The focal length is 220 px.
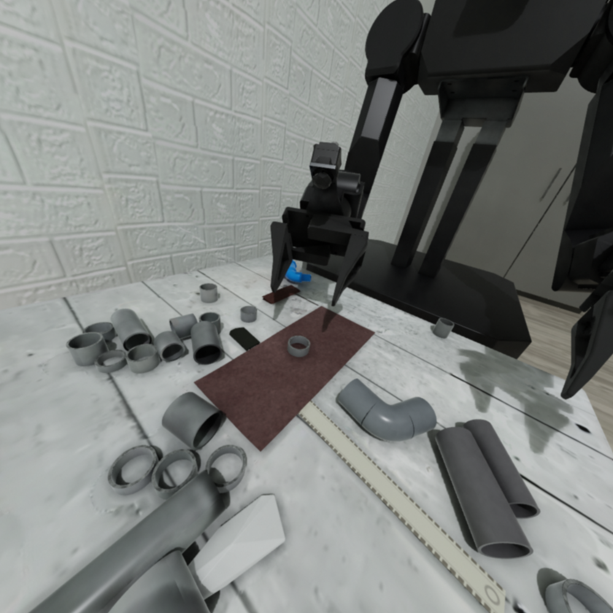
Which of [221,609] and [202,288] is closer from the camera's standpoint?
[221,609]

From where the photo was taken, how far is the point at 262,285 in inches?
16.68

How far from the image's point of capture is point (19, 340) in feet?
0.77

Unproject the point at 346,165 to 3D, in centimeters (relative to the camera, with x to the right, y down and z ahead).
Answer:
(10.6, -37.4, 59.3)

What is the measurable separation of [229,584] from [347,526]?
0.07 m

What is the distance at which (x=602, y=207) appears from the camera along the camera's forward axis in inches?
15.13

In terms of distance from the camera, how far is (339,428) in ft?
0.65

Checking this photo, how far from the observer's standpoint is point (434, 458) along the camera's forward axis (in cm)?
18.9

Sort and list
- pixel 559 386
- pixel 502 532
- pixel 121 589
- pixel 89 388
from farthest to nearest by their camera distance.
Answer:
1. pixel 559 386
2. pixel 89 388
3. pixel 502 532
4. pixel 121 589

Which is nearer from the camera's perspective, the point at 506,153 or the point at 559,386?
the point at 559,386

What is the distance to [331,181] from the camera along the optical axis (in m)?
0.22

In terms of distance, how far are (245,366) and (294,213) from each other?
192mm

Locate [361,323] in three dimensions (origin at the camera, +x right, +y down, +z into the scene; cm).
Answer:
(8.8, 2.6, 35.9)

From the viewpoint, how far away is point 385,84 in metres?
0.51

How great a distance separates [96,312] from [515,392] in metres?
0.54

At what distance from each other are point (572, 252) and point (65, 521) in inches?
26.98

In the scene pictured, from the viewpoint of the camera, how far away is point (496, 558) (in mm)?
140

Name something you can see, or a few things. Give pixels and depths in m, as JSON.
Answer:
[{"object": "large brown sheet", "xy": [289, 384], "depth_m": 0.232}, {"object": "ring", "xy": [208, 466], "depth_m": 0.155}, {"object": "white angular block", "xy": [251, 529], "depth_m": 0.128}, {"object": "grey pipe elbow", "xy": [372, 413], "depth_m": 0.188}, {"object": "long flat beige strip", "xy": [426, 529], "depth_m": 0.146}]
